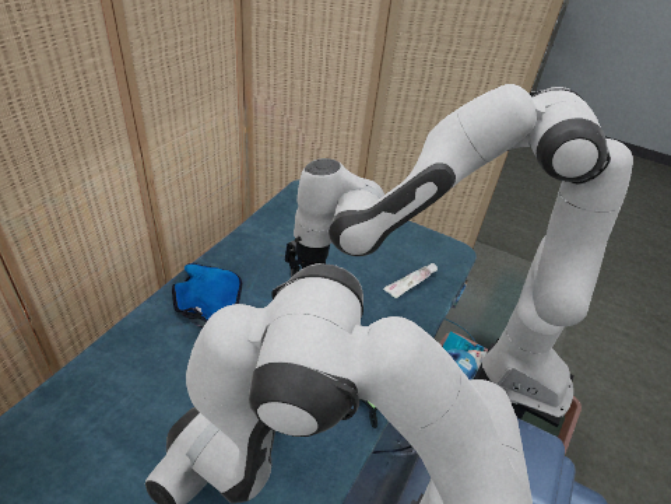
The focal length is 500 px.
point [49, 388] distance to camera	1.1 meters.
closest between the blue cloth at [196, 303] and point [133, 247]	The blue cloth at [196, 303].
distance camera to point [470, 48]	1.8 meters.
